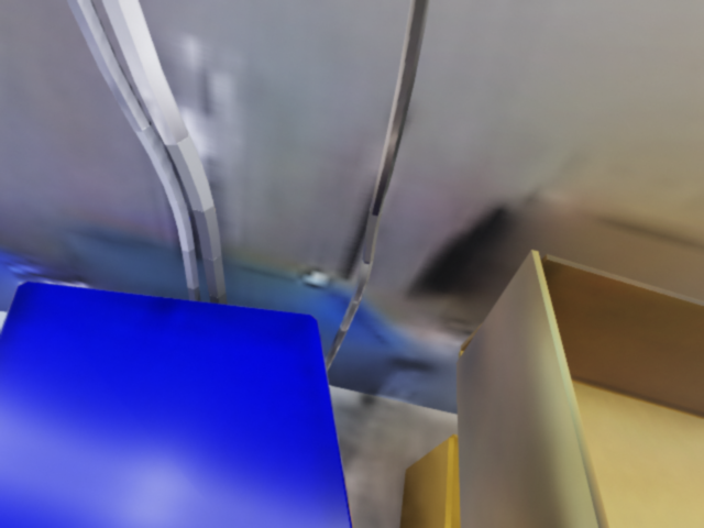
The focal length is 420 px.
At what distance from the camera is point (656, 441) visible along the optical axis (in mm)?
237

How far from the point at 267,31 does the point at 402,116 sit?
0.068 metres

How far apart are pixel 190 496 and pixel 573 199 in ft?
0.783

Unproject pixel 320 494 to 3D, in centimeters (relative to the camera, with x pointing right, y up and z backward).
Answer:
(-1.6, -11.6, -21.3)

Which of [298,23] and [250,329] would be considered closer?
[298,23]

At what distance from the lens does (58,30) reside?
18.4 centimetres

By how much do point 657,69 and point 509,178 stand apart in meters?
0.070

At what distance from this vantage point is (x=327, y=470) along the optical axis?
220 millimetres

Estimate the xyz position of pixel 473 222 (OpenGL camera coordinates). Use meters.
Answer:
(0.068, 0.023, -0.236)

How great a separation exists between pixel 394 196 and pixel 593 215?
0.104m

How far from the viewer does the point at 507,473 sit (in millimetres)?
153

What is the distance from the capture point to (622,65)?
6.45 inches

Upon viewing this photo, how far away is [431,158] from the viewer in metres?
0.208

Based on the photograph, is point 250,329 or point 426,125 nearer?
point 426,125

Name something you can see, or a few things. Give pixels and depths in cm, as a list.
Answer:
- brown cardboard box [542, 468]: 13.2 cm

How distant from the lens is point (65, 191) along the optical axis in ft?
0.866

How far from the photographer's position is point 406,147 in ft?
0.674

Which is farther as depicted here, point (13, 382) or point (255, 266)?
point (255, 266)
